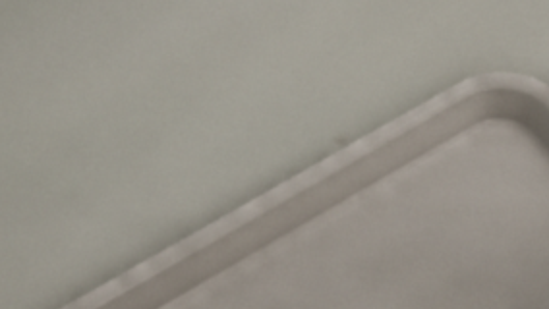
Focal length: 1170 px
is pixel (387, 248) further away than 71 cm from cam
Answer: No
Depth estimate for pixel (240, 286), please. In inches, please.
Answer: I'd say 16.8 in.
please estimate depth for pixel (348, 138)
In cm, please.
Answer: Close to 46.3 cm.
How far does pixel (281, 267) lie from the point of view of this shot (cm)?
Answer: It's about 43.0 cm away.
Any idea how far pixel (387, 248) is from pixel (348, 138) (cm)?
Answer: It's about 5.5 cm.
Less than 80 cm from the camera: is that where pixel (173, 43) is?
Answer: Yes
